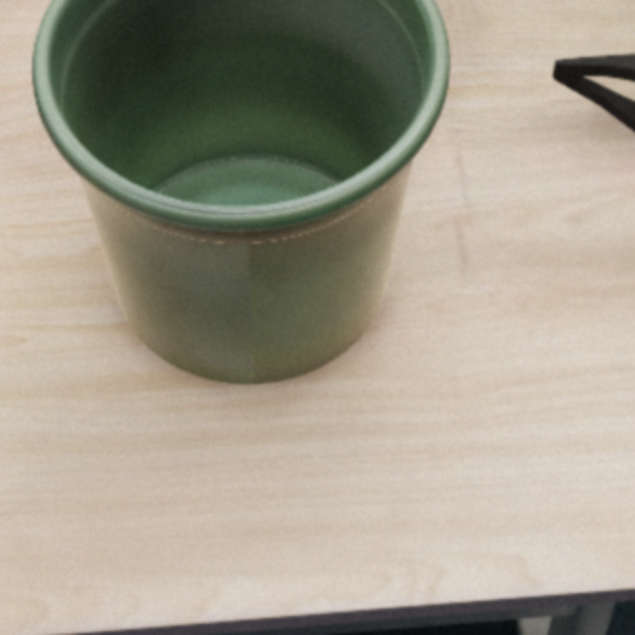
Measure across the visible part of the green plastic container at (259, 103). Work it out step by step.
Real size ≈ 20.3 cm
Opposite edges: (32, 74), (406, 191)
Size in pixels = sqrt((406 - 32)^2 + (191 - 74)^2) = 392 px
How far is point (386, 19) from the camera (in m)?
1.007
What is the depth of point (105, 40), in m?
1.007
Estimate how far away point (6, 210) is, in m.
1.116
